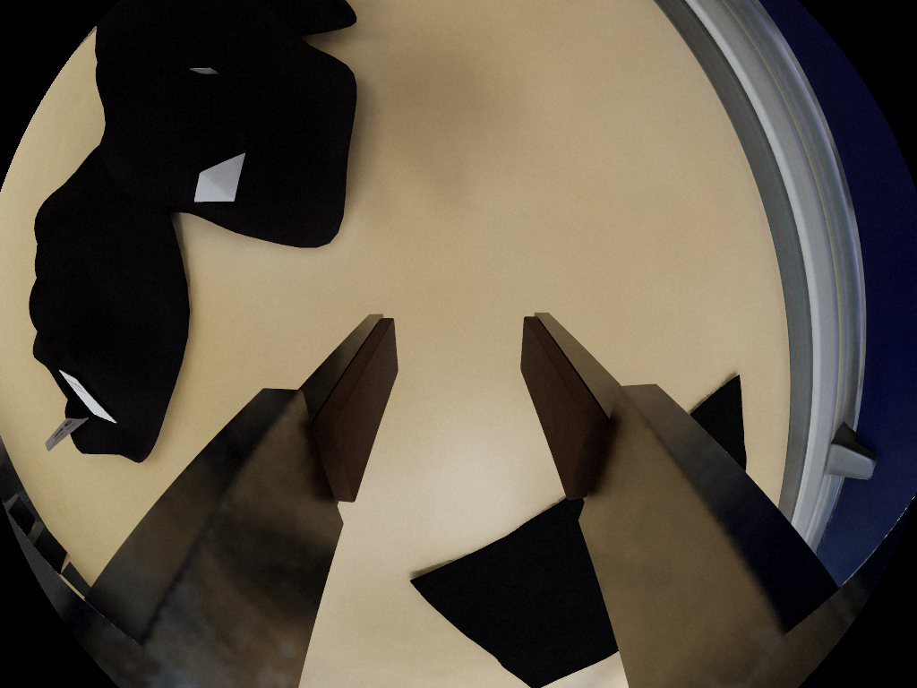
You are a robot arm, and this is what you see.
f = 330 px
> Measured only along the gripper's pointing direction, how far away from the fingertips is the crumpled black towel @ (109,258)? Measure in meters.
0.041m
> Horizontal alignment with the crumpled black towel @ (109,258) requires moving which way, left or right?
left
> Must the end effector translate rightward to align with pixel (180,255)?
no
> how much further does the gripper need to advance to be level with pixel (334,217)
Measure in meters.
0.084m
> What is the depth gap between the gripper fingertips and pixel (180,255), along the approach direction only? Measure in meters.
0.067m
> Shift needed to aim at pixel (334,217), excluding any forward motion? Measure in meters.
0.062m to the left, 0.034m up
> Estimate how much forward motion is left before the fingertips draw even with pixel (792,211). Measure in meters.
0.121m
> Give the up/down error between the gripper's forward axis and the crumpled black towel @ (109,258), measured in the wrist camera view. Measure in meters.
0.036m up
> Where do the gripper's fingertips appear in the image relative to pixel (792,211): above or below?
below
